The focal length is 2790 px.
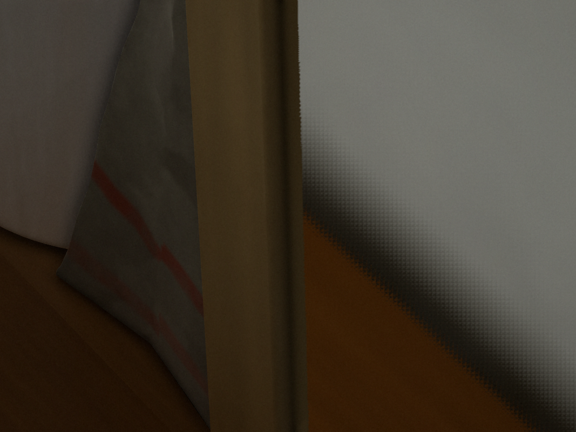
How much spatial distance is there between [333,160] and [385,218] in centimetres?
2.8

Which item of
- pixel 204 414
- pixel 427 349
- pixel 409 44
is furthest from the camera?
pixel 204 414

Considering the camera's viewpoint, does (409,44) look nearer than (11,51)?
Yes

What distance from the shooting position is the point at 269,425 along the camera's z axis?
979 mm

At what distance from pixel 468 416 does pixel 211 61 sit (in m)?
0.14

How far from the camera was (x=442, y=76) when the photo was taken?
0.79 meters

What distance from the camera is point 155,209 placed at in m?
1.06

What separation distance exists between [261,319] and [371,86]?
0.472 feet

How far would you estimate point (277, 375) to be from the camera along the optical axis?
959 mm

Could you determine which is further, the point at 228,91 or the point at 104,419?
the point at 104,419

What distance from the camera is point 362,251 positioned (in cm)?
87.8

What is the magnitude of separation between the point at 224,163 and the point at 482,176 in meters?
0.15

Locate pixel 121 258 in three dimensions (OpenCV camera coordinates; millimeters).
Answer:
(-66, 17, 1105)

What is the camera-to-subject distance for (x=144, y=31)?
3.409 feet

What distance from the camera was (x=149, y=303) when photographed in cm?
110.1

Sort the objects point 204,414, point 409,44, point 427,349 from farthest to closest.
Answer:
point 204,414, point 427,349, point 409,44

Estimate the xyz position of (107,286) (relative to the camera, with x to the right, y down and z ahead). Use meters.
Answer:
(-0.073, 0.028, 1.124)

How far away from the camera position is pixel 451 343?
0.85 metres

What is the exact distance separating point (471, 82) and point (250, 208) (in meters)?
0.16

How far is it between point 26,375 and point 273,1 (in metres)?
0.30

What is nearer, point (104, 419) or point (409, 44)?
point (409, 44)

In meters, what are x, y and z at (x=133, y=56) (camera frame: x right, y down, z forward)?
(-0.058, -0.060, 1.053)

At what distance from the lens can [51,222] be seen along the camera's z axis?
1149mm
